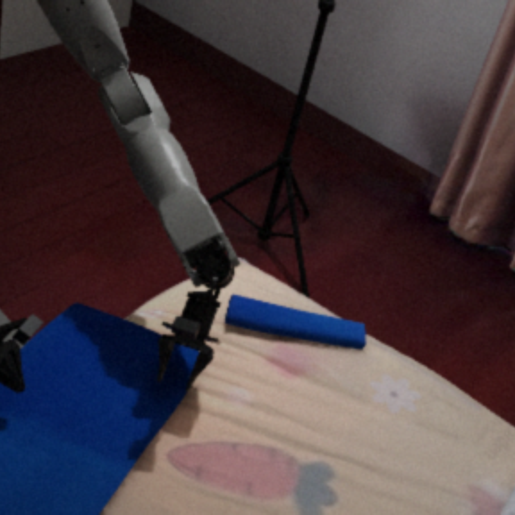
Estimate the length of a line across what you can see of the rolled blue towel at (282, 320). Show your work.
Actual size ≈ 29.1 cm
Edge pixels: (227, 308), (366, 340)
Size in pixels = √((366 - 227)² + (340 - 308)²) = 143 px
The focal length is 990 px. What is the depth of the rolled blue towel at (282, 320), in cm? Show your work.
Depth = focal length × actual size / size in pixels = 990 × 29.1 / 143 = 201.5 cm
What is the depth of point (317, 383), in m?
1.927
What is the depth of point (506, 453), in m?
1.928
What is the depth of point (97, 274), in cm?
279.0
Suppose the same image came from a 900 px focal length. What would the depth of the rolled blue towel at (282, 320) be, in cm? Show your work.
Depth = focal length × actual size / size in pixels = 900 × 29.1 / 143 = 183.1 cm
